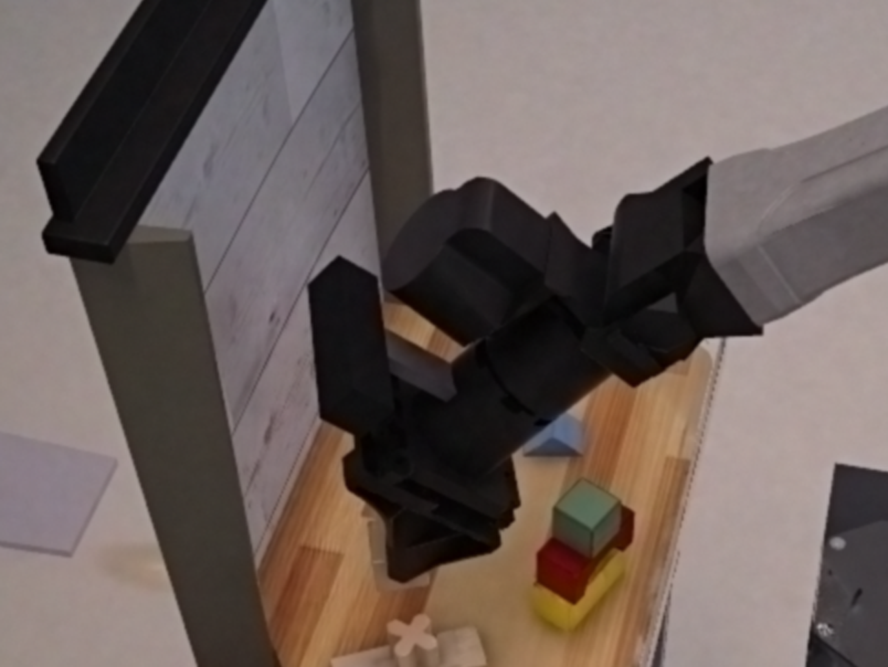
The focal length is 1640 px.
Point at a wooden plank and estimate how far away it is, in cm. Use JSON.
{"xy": [463, 653], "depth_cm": 97.1}
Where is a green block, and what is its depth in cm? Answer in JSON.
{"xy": [585, 507], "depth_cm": 94.3}
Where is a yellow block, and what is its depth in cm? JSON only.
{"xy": [567, 613], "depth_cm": 97.9}
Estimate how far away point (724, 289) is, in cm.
73.0
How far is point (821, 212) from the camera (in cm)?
70.0
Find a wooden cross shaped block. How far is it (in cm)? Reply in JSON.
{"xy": [424, 649], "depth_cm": 94.5}
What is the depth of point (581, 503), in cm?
94.5
